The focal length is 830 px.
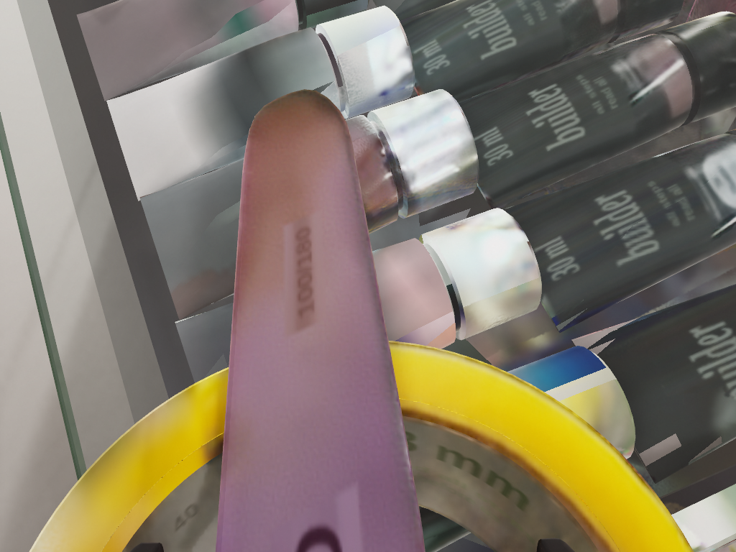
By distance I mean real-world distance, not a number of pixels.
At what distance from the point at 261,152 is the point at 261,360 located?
0.04m

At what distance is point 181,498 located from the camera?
0.13m

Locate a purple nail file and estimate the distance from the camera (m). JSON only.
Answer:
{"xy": [291, 494], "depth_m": 0.114}

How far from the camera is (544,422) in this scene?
13.0 cm

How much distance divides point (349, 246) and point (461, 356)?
26mm

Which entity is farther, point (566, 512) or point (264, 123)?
point (264, 123)

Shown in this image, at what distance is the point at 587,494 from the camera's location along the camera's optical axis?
124 mm

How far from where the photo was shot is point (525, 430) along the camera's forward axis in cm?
12.9

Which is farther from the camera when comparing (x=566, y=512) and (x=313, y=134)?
(x=313, y=134)

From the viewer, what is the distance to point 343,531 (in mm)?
111

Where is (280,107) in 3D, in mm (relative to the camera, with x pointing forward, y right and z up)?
(147, -16, 30)

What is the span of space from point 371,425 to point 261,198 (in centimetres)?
4.3

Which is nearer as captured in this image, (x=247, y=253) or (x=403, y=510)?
(x=403, y=510)

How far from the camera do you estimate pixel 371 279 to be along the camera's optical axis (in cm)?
13.0

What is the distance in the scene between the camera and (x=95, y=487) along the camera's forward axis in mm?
126

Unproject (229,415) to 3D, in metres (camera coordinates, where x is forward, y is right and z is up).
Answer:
(0.119, -0.020, -0.020)

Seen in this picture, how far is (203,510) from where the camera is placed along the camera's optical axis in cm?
14.1

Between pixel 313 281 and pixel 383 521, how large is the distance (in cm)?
3.9
